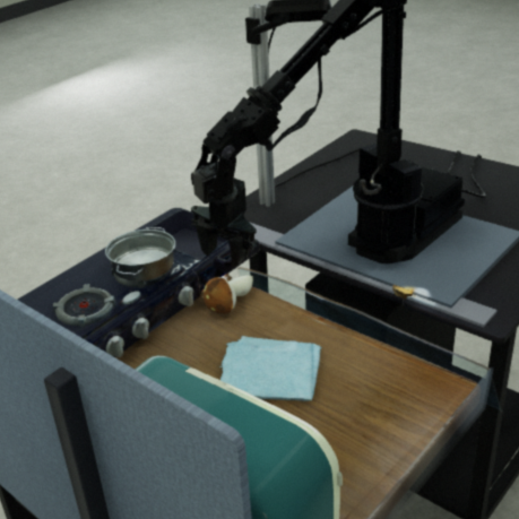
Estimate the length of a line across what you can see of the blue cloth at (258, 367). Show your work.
Physical size ~ 12.1 cm
Opposite edges: (221, 364), (317, 374)
Size in pixels = sqrt((317 - 221)**2 + (374 - 364)**2) = 97 px
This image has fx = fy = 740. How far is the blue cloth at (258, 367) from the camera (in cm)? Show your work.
Distance = focal length * physical size / size in pixels = 740 * 12.1 / 97 = 92.3 cm
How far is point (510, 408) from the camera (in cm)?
151.7
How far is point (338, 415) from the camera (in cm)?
86.5
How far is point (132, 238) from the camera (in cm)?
110.0
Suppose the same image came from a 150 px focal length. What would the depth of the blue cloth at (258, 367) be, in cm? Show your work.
Distance = focal length * physical size / size in pixels = 150 * 12.1 / 97 = 18.7 cm
